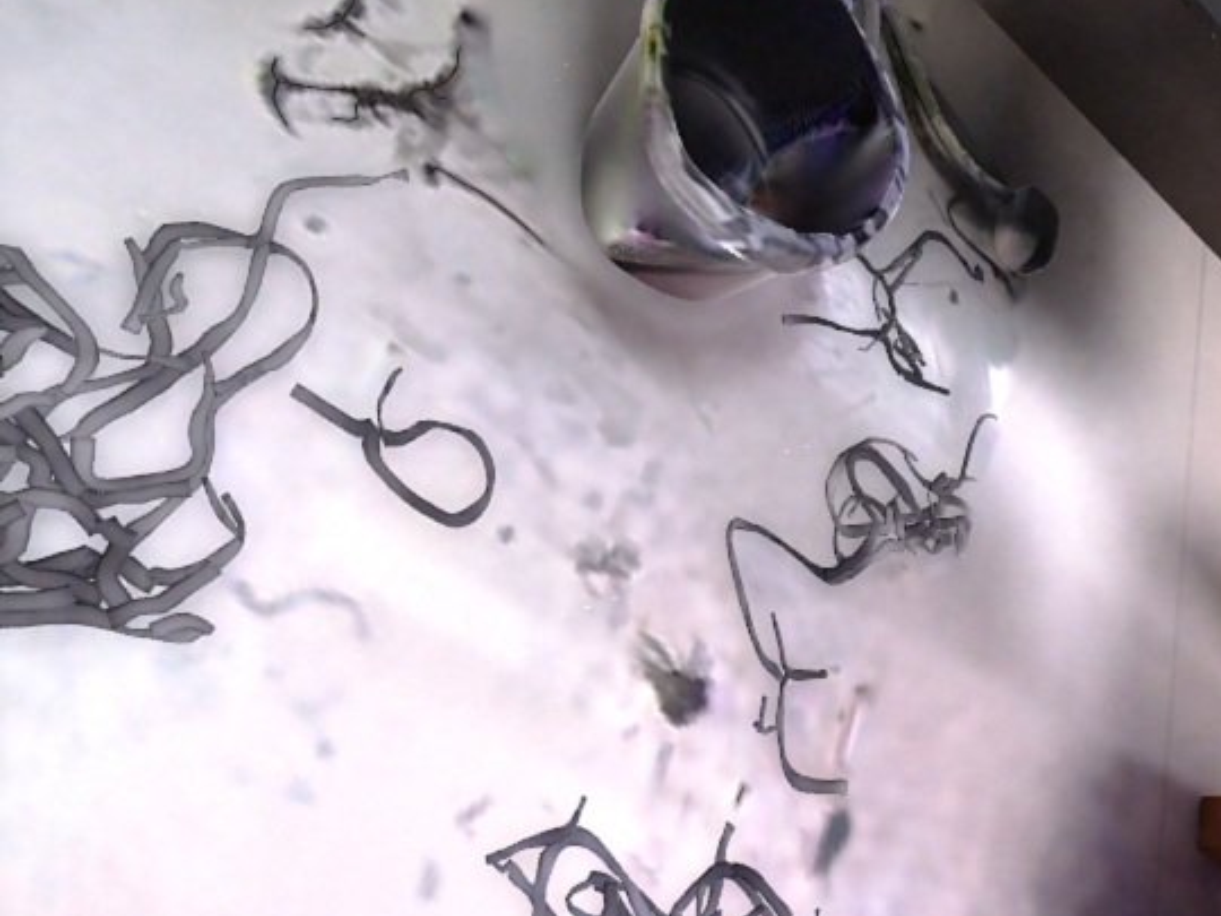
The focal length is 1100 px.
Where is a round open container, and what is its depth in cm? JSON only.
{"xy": [683, 200], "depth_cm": 39.9}
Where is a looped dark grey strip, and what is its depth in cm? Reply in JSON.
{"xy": [374, 446], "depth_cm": 36.6}
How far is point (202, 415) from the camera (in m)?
0.335
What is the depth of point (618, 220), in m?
0.435
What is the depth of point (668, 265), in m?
0.444
